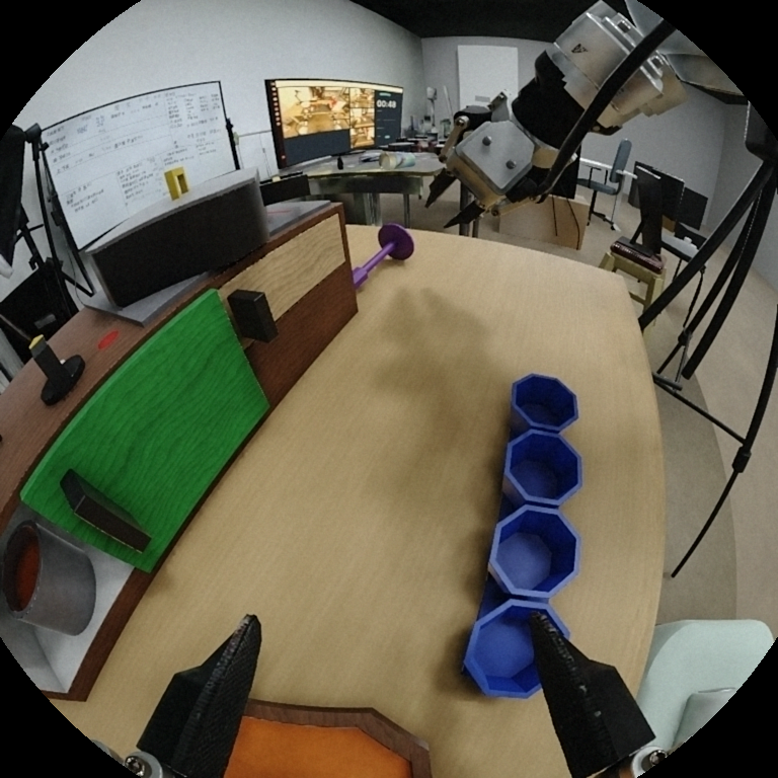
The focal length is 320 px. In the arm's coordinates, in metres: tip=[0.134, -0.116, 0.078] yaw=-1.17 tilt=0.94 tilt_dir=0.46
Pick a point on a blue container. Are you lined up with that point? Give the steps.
Blue container: at (527, 580)
Spot straight below the gripper: (402, 616)
Offset right in the image ≈ 0.065 m
Offset up in the image ≈ 0.013 m
Image right, in the arm's axes = (cos(yaw), sin(yaw)) = (cos(-1.17), sin(-1.17)) = (0.390, -0.921)
Image up, in the arm's axes = (-sin(yaw), cos(yaw)) = (0.921, 0.390)
Move = offset right · image right + offset up · image up = 0.065 · (0.390, -0.921) + 0.013 · (0.921, 0.390) = (0.037, -0.055) m
Target = tip + move = (0.134, -0.116) + (0.037, -0.055) = (0.171, -0.171) m
Length of the move = √(0.037² + (-0.055)²) = 0.066 m
Lined up (within 0.02 m)? 0.066 ≥ 0.02, so no
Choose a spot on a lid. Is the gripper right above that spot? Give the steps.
Lid: at (204, 196)
Spot straight below the gripper: (402, 616)
Offset right in the image ≈ -0.088 m
Offset up in the image ≈ 0.145 m
Image right, in the arm's axes = (cos(yaw), sin(yaw)) = (cos(-1.17), sin(-1.17)) = (0.390, -0.921)
Image up, in the arm's axes = (-sin(yaw), cos(yaw)) = (0.921, 0.390)
Move = offset right · image right + offset up · image up = -0.088 · (0.390, -0.921) + 0.145 · (0.921, 0.390) = (0.099, 0.138) m
Target = tip + move = (0.134, -0.116) + (0.099, 0.138) = (0.233, 0.022) m
Length of the move = √(0.099² + 0.138²) = 0.170 m
Lined up (within 0.02 m)? 0.170 ≥ 0.02, so no
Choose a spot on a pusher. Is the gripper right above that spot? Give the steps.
Pusher: at (392, 233)
Spot straight below the gripper: (402, 616)
Offset right in the image ≈ -0.001 m
Offset up in the image ≈ 0.379 m
Image right, in the arm's axes = (cos(yaw), sin(yaw)) = (cos(-1.17), sin(-1.17)) = (0.390, -0.921)
Image up, in the arm's axes = (-sin(yaw), cos(yaw)) = (0.921, 0.390)
Move = offset right · image right + offset up · image up = -0.001 · (0.390, -0.921) + 0.379 · (0.921, 0.390) = (0.349, 0.149) m
Target = tip + move = (0.134, -0.116) + (0.349, 0.149) = (0.483, 0.033) m
Length of the move = √(0.349² + 0.149²) = 0.379 m
Lined up (within 0.02 m)? 0.379 ≥ 0.02, so no
